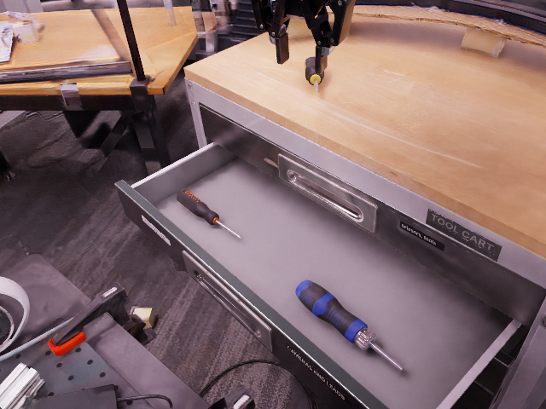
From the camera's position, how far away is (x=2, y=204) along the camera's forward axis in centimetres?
204.4

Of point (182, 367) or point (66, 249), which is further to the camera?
point (66, 249)

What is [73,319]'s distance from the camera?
567 millimetres

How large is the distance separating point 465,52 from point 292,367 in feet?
1.988

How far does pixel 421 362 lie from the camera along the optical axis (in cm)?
62.7

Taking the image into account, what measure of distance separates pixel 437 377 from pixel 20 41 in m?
1.503

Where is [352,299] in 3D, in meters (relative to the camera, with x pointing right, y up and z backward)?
(0.118, -0.141, -0.711)

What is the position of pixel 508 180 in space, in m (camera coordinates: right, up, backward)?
(0.277, 0.029, -0.569)

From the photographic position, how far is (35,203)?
6.665ft

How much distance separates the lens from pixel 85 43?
1.434 meters

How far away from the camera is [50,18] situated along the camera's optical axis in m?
1.634

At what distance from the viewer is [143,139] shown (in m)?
1.313

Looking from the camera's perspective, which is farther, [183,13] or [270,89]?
[183,13]

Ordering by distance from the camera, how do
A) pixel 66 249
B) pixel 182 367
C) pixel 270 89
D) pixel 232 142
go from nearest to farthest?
pixel 270 89, pixel 232 142, pixel 182 367, pixel 66 249

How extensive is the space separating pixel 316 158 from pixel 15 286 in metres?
0.436

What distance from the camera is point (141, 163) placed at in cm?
220.4

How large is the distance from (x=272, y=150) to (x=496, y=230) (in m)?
0.374
